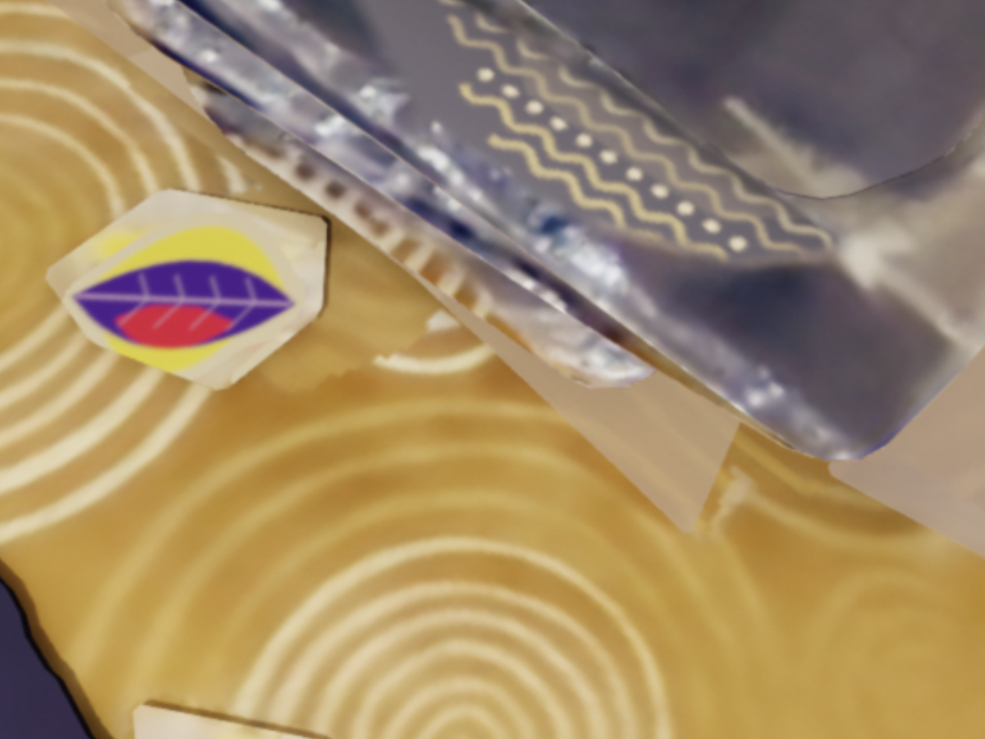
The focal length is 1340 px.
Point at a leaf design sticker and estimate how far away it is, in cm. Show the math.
Position in the image: (239, 300)
Opposite edges: (55, 263), (318, 313)
Size in pixels = √((318 − 55)² + (313 − 263)²) = 268 px
True size ≈ 7.0 cm
Depth = focal length × true size ÷ size in pixels = 1340 × 7.0 ÷ 268 = 35.0 cm
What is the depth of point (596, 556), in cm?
35.7
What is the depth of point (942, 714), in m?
0.36
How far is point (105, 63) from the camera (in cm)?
38.8
